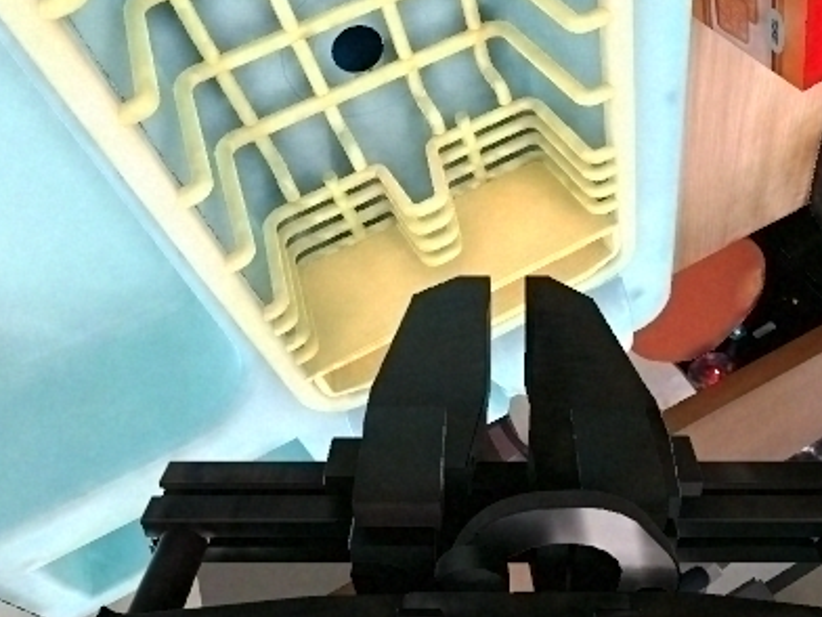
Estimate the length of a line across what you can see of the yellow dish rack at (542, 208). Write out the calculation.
Actual size ≈ 14.1 cm
Opposite edges: (78, 117), (635, 117)
Size in pixels = 635 − 78 = 557 px
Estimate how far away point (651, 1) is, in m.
0.193
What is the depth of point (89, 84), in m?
0.136
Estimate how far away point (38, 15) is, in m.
0.125
